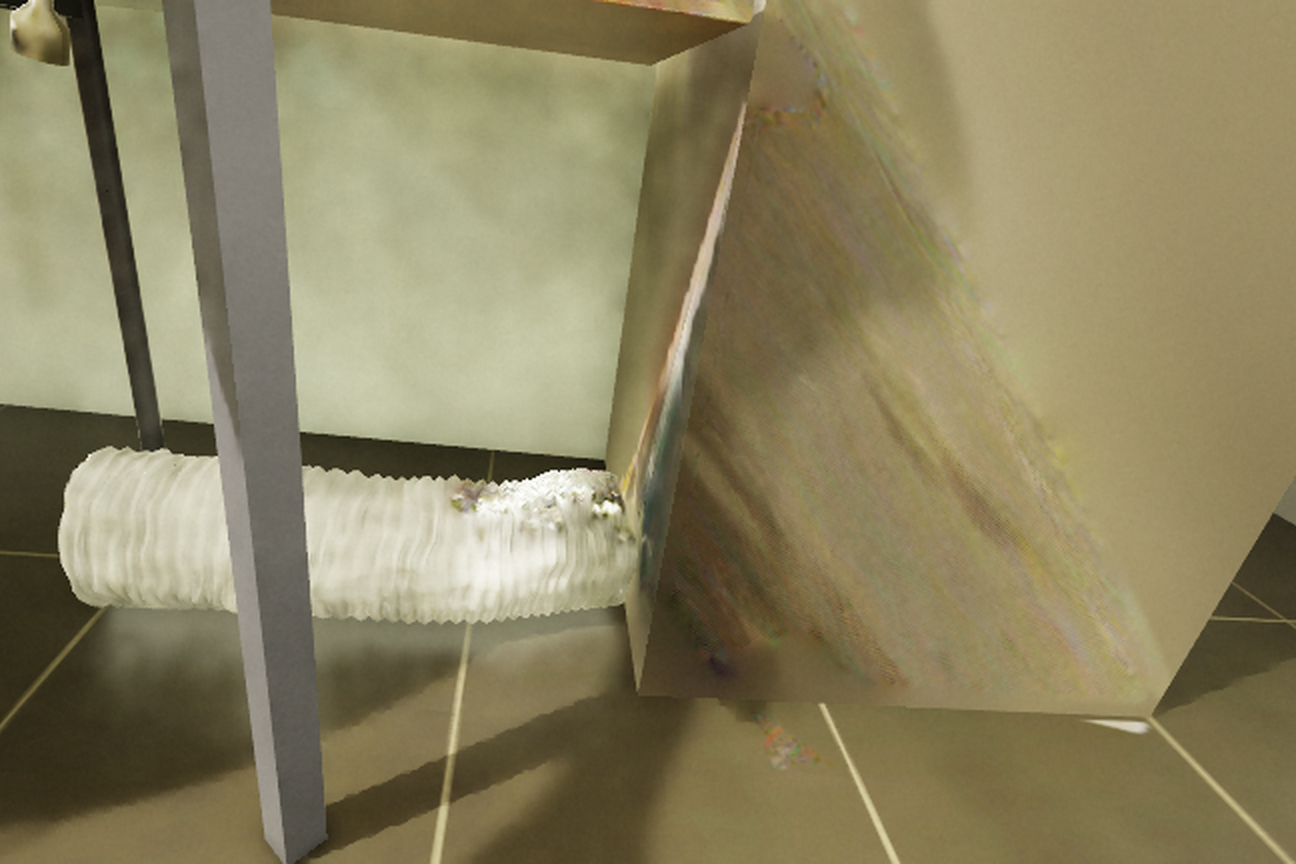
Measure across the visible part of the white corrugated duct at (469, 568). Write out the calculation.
Actual size ≈ 19.3 cm
Opposite edges: (469, 621), (470, 480)
Size in pixels = √((470 - 469)² + (621 - 480)²) = 141 px
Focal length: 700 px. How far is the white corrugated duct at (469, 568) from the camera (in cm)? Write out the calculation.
Depth = focal length × actual size / size in pixels = 700 × 19.3 / 141 = 95.8 cm
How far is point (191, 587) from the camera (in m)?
0.881
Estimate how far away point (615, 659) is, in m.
0.990
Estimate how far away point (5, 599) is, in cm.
93.9
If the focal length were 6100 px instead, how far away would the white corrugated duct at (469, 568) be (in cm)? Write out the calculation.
Depth = focal length × actual size / size in pixels = 6100 × 19.3 / 141 = 835.0 cm
